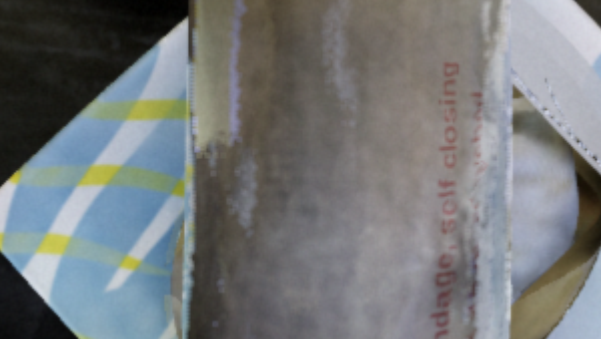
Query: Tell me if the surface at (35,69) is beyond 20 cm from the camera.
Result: yes
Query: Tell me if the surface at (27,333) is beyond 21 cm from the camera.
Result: yes
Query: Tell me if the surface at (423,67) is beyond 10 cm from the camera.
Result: no
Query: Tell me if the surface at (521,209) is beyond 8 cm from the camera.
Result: yes
